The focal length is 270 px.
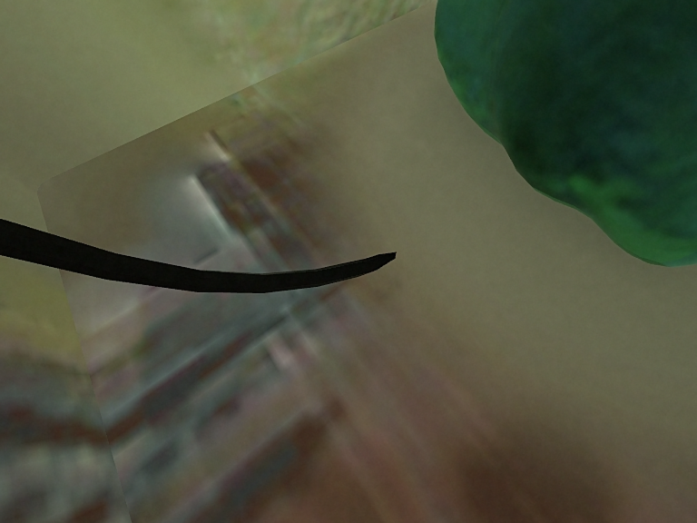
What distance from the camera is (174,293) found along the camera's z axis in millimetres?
118

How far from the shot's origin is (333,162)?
0.482 feet

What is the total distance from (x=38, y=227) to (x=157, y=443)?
121mm

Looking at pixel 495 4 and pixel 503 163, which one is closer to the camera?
pixel 495 4

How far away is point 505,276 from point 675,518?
84mm

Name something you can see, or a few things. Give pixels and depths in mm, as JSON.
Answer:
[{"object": "black cord", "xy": [45, 254], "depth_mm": 56}]

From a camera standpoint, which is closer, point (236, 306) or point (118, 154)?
point (236, 306)

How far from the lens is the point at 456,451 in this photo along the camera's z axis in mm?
89

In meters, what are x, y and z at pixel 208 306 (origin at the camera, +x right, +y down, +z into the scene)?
(-0.060, 0.019, 0.114)

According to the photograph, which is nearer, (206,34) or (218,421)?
(218,421)

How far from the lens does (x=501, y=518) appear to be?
8.2 centimetres

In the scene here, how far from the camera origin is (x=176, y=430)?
95 mm

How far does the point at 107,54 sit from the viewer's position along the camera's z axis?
0.130m

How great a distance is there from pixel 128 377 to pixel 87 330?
0.098ft

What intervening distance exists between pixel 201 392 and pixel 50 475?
0.039 m

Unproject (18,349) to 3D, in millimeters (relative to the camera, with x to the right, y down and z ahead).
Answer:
(-106, 28, 87)

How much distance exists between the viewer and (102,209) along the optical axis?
0.140 meters

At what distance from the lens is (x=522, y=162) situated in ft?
0.366
